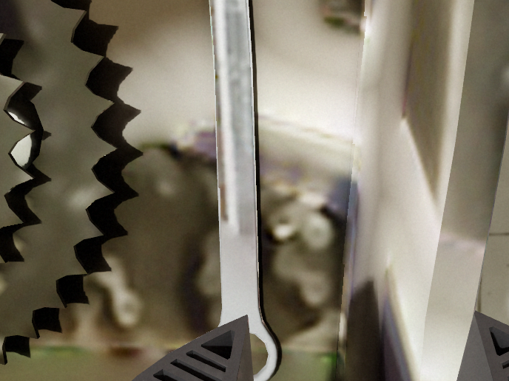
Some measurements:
<question>Quick one: fingertip distance to the silver wrench @ [233, 115]? Use a full sentence.</question>
<answer>The distance from the fingertips to the silver wrench @ [233, 115] is 11.3cm.</answer>
<question>What is the lateral distance, with direction, from the gripper tips to the spot at [391, 88]? Use a full sentence.</question>
<answer>To be in line with the spot at [391, 88], the fingertips should slide 1.3cm right.</answer>
<question>Sideways adjustment for the spot at [240, 263]? Use a full sentence.</question>
<answer>The horizontal offset in the image from the tool tip to the spot at [240, 263] is 3.2cm left.</answer>
<question>Is the spot at [391, 88] beyond where the jaws end up after a 7cm advance along their pointing direction? Return a boolean.</question>
<answer>true</answer>
<question>How far in the gripper's pointing direction does the spot at [240, 263] lie beyond the fingertips? Use a full sentence.</question>
<answer>The remaining forward travel before the fingers are even with the spot at [240, 263] is 8.2cm.</answer>
